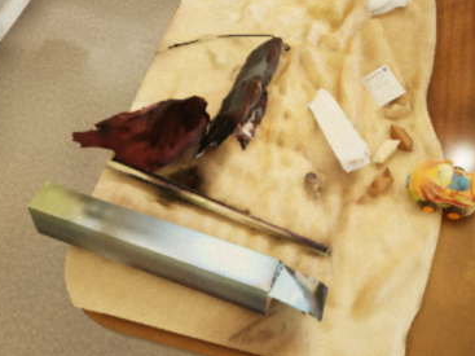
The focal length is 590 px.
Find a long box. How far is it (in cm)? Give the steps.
Location: (256, 284)
Edge pixels: (32, 200), (324, 306)
Span in pixels = √((324 − 32)² + (306 − 200)²) = 311 px
Physical span ≈ 51.1 cm
Depth = focal length × physical span / span in pixels = 590 × 51.1 / 311 = 96.9 cm
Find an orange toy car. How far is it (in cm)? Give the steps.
Location: (427, 187)
Edge pixels: (440, 205), (452, 161)
Span in pixels = √((452 − 440)² + (205 − 161)²) = 46 px
Physical span ≈ 8.0 cm
Depth = focal length × physical span / span in pixels = 590 × 8.0 / 46 = 102.6 cm
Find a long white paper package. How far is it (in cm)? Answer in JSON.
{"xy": [322, 110], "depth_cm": 113.7}
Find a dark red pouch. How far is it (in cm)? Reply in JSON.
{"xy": [153, 136], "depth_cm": 114.0}
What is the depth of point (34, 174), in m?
2.056
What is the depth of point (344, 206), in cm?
106.5
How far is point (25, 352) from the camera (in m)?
1.682
